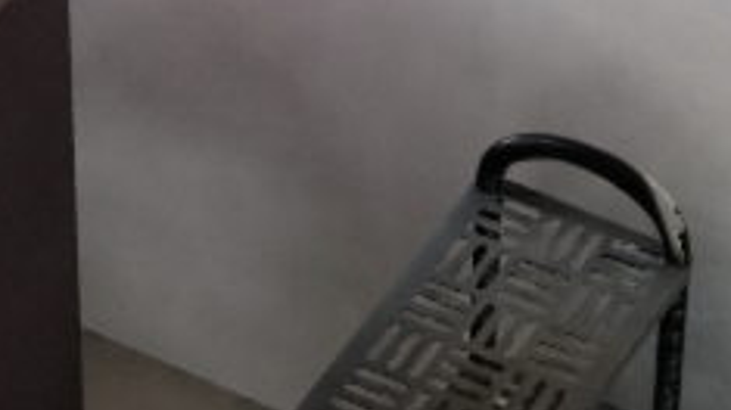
I'm wondering how far the spot at pixel (533,352) is from the spot at pixel (670,343). I need it in feet.
Around 0.6 ft

The spot at pixel (409,399) closer than 7 ft to the lens? Return a boolean.
False

Straight-line distance, the spot at pixel (667,237) to the spot at pixel (409,399)? I need it in feet.
Around 0.9 ft

